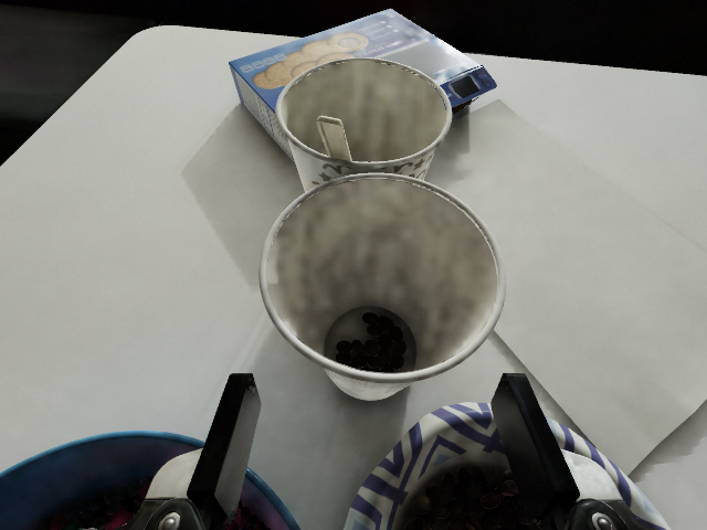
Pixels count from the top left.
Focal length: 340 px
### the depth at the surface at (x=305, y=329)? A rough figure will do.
approximately 17 centimetres

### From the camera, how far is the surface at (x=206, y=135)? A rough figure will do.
approximately 33 centimetres

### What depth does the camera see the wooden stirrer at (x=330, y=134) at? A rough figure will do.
approximately 13 centimetres

